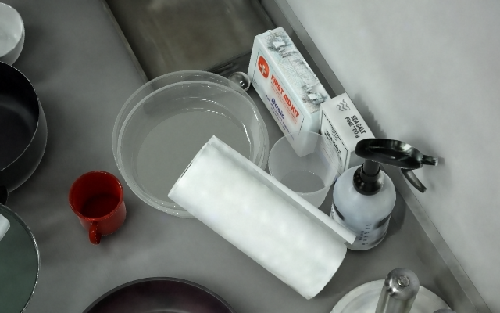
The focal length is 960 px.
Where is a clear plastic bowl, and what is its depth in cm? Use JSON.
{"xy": [200, 88], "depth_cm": 171.5}
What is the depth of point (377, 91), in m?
1.516
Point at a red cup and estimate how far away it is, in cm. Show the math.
Position in the image: (91, 194)
Edge pixels: (84, 174), (115, 230)
Apparent size = √((115 - 84)² + (230 - 174)²) = 64 px
Real size ≈ 11.0 cm
Distance = focal length × real size / apparent size = 960 × 11.0 / 64 = 165.0 cm
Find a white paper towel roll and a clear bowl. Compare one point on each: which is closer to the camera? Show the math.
White paper towel roll: pixel (266, 229), depth ≈ 149.0 cm
Clear bowl: pixel (151, 170), depth ≈ 168.7 cm
Compare the depths: 149.0 < 168.7
Answer: white paper towel roll
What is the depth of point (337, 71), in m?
1.649
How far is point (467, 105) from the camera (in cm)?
123.9
